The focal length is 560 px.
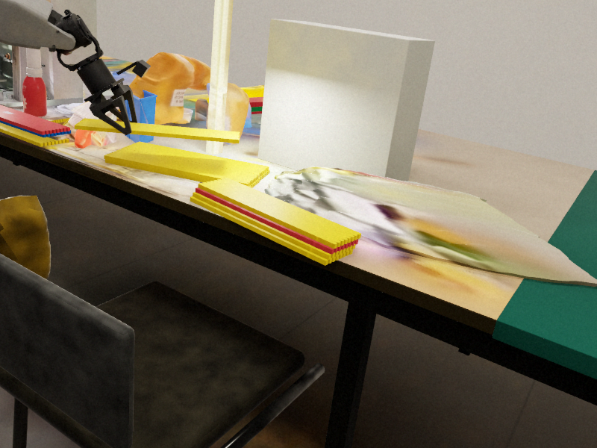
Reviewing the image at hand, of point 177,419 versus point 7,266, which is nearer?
point 7,266

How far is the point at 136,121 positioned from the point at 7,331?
552mm

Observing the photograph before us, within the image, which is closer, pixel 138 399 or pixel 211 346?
pixel 138 399

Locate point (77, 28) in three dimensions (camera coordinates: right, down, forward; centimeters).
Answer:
(-43.1, -38.2, 107.7)

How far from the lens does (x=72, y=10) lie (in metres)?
1.625

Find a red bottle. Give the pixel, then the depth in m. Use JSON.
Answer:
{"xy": [35, 103], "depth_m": 1.506}

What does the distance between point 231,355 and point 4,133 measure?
78.5 centimetres

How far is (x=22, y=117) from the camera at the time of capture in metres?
1.383

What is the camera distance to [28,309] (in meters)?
0.775

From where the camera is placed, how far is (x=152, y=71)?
4.690ft

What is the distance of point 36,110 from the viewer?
59.66 inches

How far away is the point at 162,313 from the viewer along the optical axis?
1220 millimetres

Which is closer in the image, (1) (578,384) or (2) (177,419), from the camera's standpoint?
(1) (578,384)

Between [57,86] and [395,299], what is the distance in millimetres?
1291

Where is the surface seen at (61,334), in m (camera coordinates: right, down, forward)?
(-0.312, 0.145, 0.744)

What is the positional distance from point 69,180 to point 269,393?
657mm

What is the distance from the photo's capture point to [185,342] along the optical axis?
3.721ft

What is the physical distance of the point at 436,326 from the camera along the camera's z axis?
0.844m
